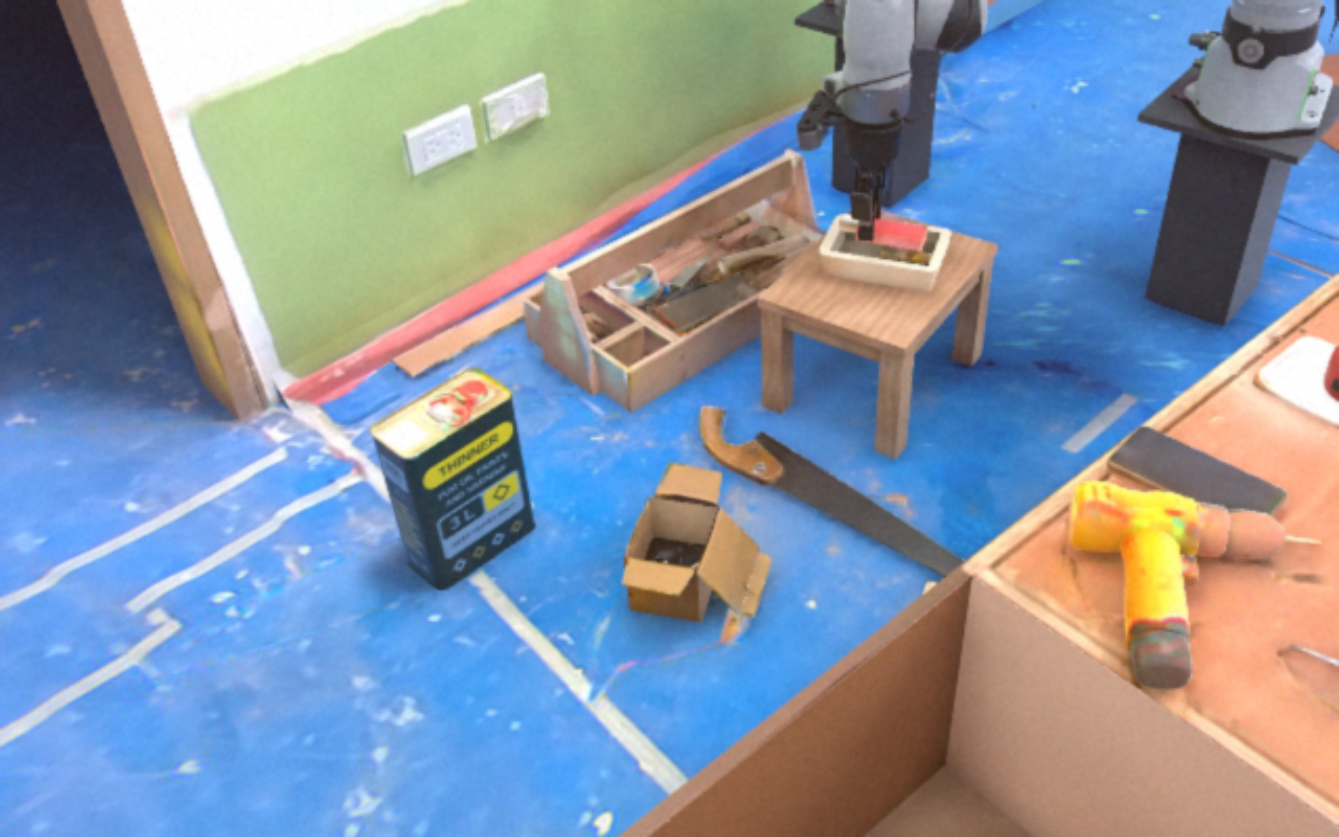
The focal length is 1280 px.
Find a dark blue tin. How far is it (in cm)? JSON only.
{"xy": [448, 490], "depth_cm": 159.7}
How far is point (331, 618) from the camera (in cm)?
165.3
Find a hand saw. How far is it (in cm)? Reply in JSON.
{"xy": [747, 459], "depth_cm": 181.2}
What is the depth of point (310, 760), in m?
1.488
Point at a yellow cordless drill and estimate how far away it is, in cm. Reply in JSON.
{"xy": [1164, 528], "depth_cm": 117.1}
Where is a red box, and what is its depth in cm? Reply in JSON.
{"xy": [900, 231], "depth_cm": 177.0}
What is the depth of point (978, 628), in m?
1.237
